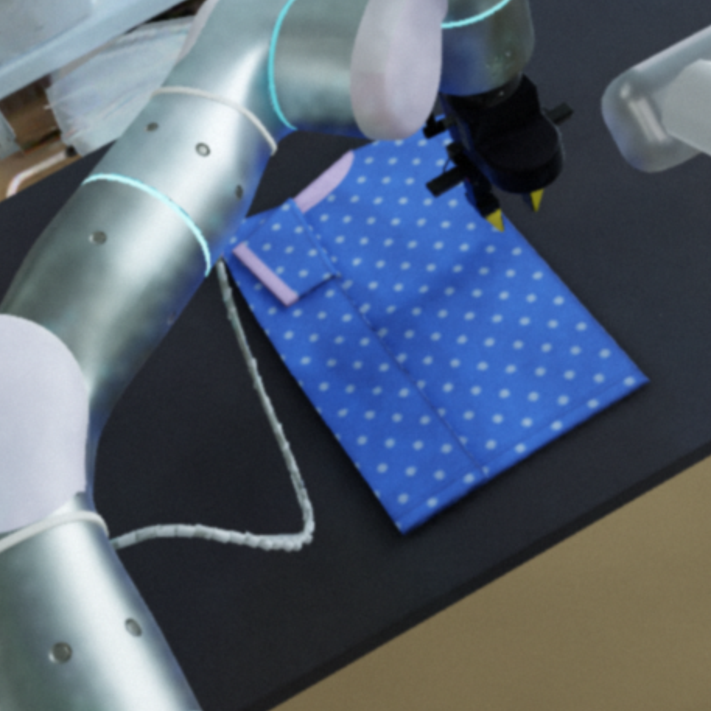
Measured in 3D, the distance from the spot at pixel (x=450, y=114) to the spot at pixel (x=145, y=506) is 43.3 centimeters.
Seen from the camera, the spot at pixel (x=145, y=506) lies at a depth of 111.3 centimeters.
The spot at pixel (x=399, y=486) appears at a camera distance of 104.4 centimeters.
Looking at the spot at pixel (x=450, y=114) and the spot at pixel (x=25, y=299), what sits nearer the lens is the spot at pixel (x=25, y=299).
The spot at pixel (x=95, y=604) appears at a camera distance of 58.6 centimeters.
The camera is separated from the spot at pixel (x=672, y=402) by 103.0 centimeters.
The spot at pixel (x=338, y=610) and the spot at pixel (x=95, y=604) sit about 44.2 centimeters from each other.
